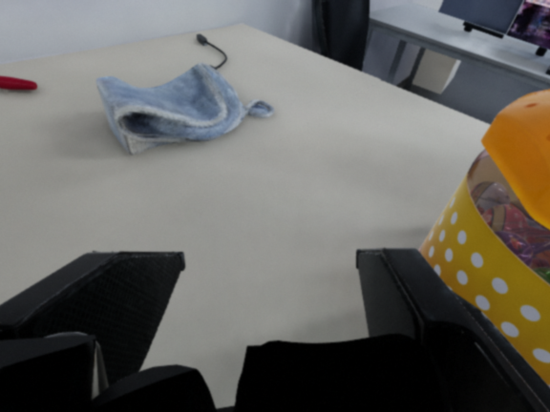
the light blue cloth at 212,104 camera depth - 46.4 cm
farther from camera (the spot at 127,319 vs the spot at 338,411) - The spot at 127,319
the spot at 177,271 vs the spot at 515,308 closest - The spot at 177,271
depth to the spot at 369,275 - 7.5 cm
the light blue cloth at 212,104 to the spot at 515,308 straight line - 42.6 cm
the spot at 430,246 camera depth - 19.6 cm
